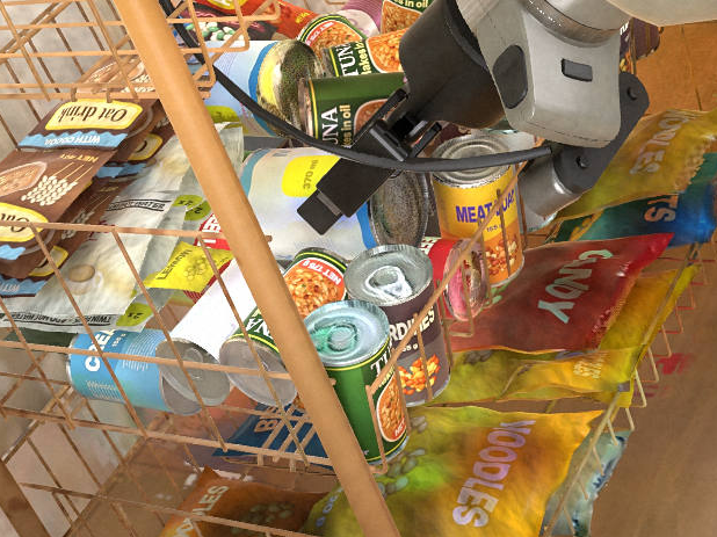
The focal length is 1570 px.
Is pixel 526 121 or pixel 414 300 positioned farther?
pixel 414 300

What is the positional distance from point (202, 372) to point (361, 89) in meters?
0.233

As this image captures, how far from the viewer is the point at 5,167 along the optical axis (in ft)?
3.584

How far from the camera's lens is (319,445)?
1.287m

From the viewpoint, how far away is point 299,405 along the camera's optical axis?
38.86 inches

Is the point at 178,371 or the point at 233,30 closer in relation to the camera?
the point at 178,371

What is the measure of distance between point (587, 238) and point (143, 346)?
1.650 feet

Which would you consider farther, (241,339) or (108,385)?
(108,385)

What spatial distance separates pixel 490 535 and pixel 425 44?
39.9 cm

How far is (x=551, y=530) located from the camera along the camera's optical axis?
43.41 inches

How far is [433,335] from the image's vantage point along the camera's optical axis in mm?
943

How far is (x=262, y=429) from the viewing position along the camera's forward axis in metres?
1.327

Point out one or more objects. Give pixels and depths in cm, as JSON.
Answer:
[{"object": "copper-brown wire rack", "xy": [144, 28], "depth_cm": 74.1}]

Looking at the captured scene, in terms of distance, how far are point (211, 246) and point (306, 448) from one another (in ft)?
0.986

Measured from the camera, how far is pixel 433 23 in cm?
86.4

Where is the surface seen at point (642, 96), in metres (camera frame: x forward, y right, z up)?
(0.912, 0.165, 0.100)

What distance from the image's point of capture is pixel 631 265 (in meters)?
1.254

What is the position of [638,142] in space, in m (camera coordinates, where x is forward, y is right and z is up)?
(1.362, 0.243, 0.110)
